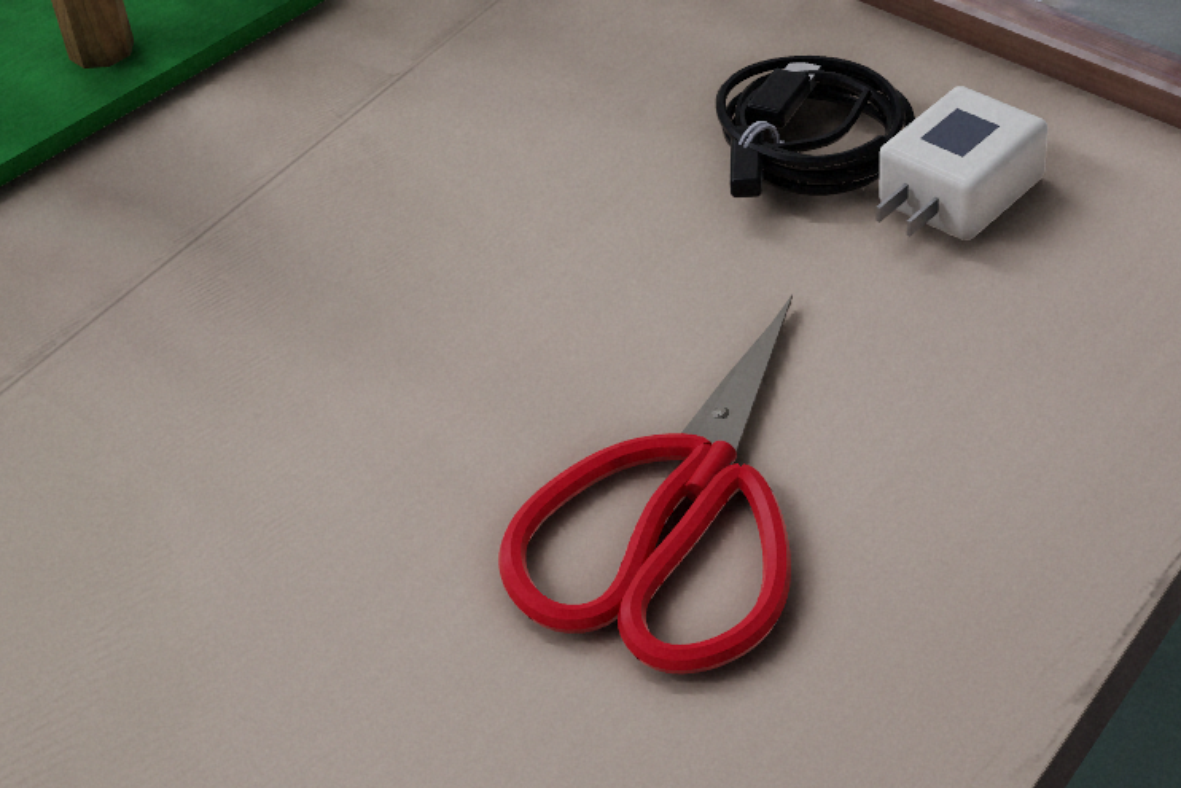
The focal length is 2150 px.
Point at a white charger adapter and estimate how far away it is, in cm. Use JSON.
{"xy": [946, 167], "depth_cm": 72.1}
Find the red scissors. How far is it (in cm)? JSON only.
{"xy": [707, 456], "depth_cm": 65.6}
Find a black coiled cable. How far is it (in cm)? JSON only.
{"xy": [782, 94], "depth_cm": 77.1}
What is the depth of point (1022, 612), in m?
0.61
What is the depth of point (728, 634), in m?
0.60
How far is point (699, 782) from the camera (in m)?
0.58
